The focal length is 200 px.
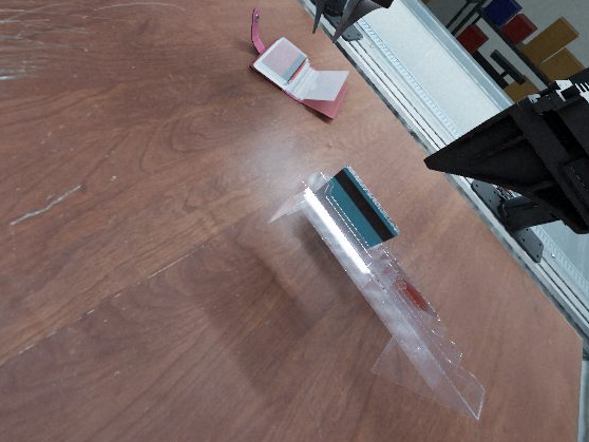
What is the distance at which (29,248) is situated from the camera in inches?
5.92

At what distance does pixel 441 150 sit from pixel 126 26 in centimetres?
41.4

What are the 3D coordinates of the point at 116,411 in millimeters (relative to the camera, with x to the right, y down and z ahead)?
(-130, 138, 142)

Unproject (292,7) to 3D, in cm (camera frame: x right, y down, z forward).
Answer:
(-0.6, -44.9, 40.8)

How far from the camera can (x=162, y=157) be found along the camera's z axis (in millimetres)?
211

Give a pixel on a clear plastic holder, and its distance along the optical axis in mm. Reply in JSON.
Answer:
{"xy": [405, 363], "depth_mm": 203}

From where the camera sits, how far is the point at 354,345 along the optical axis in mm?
224

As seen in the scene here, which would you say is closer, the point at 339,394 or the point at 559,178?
the point at 559,178

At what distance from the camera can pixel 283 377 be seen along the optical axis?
189 millimetres

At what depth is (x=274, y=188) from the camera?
9.89 inches

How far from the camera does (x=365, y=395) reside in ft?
0.70

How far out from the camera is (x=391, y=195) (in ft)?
1.07

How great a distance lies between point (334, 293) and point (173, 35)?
0.41 metres

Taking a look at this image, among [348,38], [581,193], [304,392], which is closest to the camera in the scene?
[581,193]

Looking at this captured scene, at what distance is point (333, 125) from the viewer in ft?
1.09

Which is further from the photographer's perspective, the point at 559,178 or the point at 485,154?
the point at 485,154

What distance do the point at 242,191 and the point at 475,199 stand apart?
47.4cm

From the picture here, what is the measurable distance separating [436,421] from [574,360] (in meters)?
0.34

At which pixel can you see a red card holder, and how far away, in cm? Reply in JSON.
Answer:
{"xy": [277, 66], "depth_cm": 30.5}
